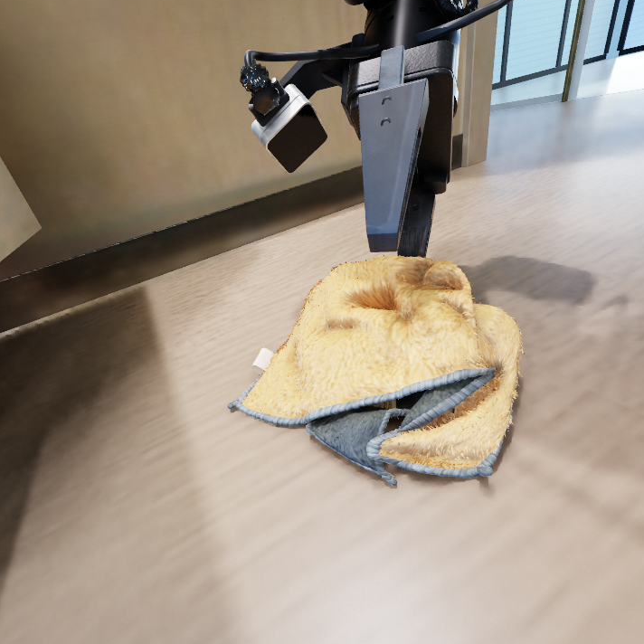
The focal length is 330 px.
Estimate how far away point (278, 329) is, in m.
0.273
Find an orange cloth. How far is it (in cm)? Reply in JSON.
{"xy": [372, 360], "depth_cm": 17.0}
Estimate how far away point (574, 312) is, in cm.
21.3
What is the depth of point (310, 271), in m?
0.361
